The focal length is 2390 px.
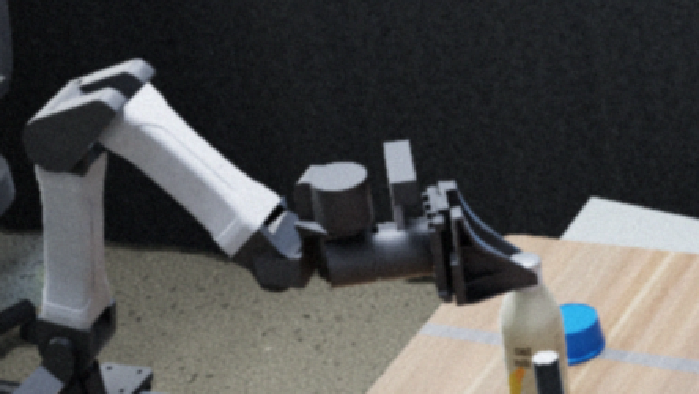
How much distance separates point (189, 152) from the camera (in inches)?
93.49

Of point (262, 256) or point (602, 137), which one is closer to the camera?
point (262, 256)

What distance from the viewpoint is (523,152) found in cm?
419.9

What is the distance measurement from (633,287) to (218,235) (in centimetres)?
53.5

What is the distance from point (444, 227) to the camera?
7.640 ft

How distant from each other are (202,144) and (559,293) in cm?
51.4

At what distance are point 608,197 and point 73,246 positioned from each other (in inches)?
72.81

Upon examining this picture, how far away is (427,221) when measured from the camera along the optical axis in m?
2.35

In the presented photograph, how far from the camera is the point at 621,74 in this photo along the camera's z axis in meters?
4.03

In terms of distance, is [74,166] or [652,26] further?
[652,26]

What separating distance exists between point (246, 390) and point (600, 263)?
5.309 ft

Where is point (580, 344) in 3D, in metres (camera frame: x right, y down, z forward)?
(0.246, 0.157, 2.554)

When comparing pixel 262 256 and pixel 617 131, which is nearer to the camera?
pixel 262 256

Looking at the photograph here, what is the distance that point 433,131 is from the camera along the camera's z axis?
4.28 m

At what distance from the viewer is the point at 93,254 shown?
8.176ft

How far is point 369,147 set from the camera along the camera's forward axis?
14.357ft

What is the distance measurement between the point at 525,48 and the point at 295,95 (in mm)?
490

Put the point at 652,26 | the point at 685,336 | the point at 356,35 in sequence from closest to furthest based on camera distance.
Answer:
the point at 685,336
the point at 652,26
the point at 356,35

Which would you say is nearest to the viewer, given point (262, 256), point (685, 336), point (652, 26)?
point (262, 256)

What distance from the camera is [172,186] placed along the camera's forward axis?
2389mm

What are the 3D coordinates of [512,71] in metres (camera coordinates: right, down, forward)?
(0.281, -0.216, 4.125)

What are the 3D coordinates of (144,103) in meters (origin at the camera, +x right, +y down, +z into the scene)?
(-0.204, -0.093, 2.376)

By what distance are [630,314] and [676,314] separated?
1.99 inches
